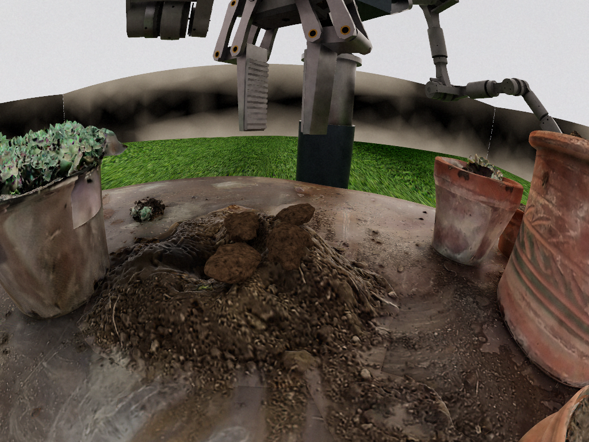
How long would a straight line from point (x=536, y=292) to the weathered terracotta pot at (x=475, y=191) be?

About 11.0 centimeters

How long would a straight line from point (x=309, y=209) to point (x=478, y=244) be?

About 18.7 centimeters

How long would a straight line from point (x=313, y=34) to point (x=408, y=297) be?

About 20.7 centimeters

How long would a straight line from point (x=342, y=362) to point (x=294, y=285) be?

About 5.9 centimeters

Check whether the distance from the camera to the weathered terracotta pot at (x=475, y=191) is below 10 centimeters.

No

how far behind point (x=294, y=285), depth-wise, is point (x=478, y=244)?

About 5.9 centimeters

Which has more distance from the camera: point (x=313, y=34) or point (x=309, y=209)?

Point (x=309, y=209)

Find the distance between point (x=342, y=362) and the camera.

About 13.6 centimeters

